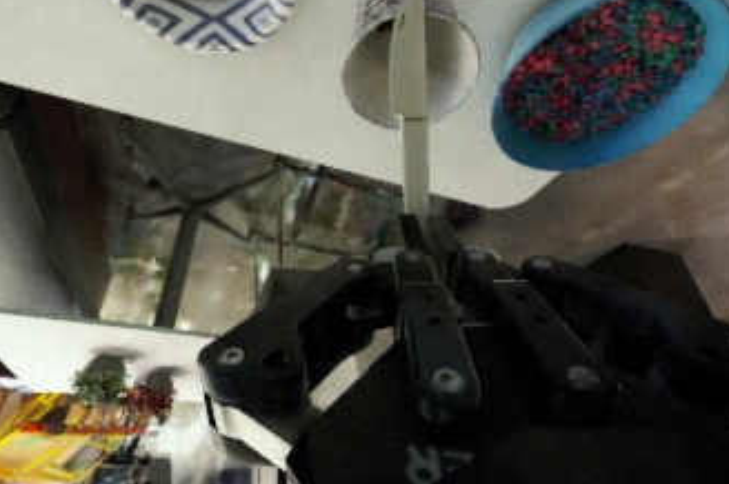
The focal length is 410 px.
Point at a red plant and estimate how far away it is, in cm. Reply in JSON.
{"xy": [161, 389], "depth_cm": 120.6}
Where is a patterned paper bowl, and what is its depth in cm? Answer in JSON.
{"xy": [270, 3], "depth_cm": 31.3}
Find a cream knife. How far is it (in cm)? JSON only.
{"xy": [401, 98], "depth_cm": 18.2}
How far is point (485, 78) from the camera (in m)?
0.399
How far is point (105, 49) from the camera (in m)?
0.372
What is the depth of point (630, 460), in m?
0.042
